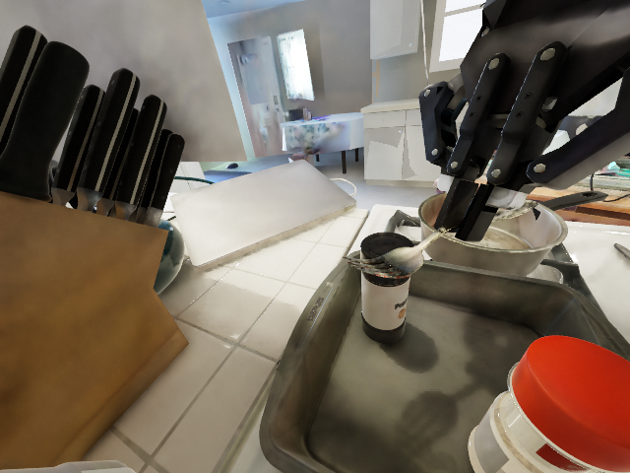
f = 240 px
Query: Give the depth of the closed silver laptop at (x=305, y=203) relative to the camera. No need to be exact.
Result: ~21 inches
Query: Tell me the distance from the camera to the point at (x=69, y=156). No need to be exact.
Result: ~9 inches
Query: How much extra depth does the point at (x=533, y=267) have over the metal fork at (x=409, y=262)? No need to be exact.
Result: ~5 inches
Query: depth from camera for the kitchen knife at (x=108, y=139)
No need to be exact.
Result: ~8 inches
